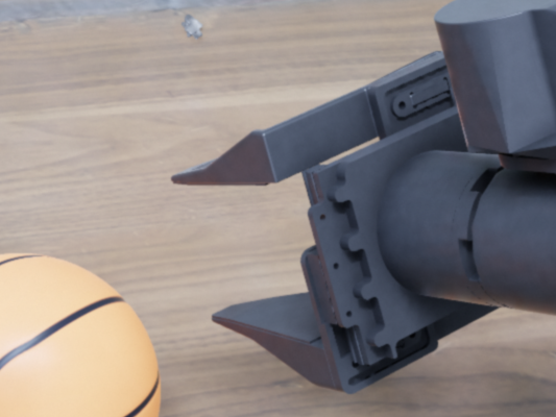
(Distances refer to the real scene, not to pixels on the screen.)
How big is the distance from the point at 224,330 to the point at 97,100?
0.161 metres

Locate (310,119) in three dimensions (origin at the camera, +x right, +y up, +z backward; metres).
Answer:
(0.013, 0.034, -0.857)

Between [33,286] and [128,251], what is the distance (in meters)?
0.184

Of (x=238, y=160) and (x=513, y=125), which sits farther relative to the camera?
(x=238, y=160)

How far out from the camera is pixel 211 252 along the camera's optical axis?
43.74 inches

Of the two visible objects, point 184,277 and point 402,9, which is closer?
point 184,277

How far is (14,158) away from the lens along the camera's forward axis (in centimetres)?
112.3

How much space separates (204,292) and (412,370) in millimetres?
109

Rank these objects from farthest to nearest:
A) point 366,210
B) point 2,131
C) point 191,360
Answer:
point 2,131 > point 191,360 > point 366,210

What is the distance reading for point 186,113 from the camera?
3.853ft

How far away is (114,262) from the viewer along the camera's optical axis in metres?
1.092

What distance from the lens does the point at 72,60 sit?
1.181 m

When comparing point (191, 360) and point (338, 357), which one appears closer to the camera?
point (338, 357)

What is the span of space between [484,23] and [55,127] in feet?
1.426

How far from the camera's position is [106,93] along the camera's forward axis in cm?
117.1

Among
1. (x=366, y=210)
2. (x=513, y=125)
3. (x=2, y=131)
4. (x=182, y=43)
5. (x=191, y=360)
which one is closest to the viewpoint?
(x=513, y=125)

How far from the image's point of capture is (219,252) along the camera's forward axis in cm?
111.2

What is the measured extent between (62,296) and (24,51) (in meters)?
0.291

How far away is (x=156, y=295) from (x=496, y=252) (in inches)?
12.68

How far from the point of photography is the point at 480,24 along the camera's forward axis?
2.470 feet

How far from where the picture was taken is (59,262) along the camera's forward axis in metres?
0.943

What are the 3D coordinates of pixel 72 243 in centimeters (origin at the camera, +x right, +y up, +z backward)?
(-10.2, -1.7, -109.4)

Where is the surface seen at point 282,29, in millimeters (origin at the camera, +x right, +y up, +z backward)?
(2, 100, -1237)
